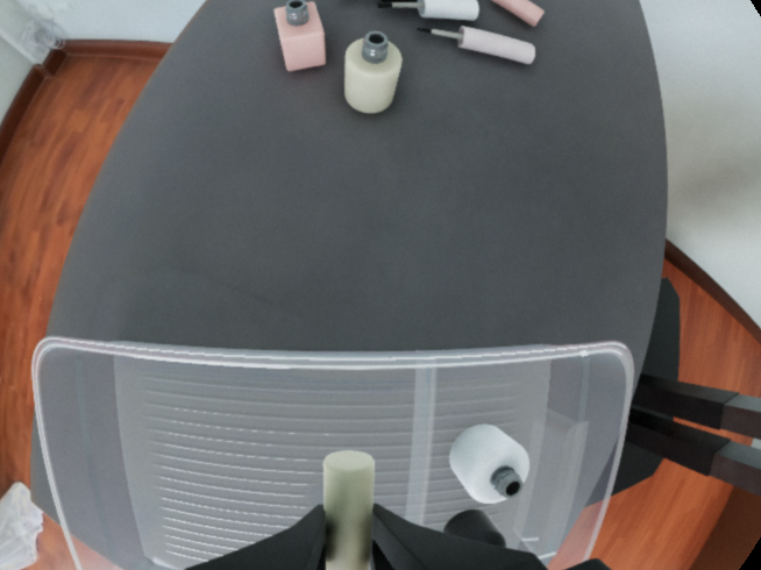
Query: Of the pink square bottle near 301,37 and the cream bottle near 364,83, which do my fingertips lie closer to?
Result: The cream bottle.
Query: lateral delta fingertips to the pale pink brush cap near 497,43
Use cm. Roughly is fine.
Result: Right: 10 centimeters.
Query: from the fingertips, is the white bottle near 496,465 under 4 centimeters away
Yes or no?
Result: No.
Query: What is the remaining forward travel for the fingers to reach the pale pink brush cap near 497,43? Use cm. Roughly is fine.
Result: 5 centimeters.
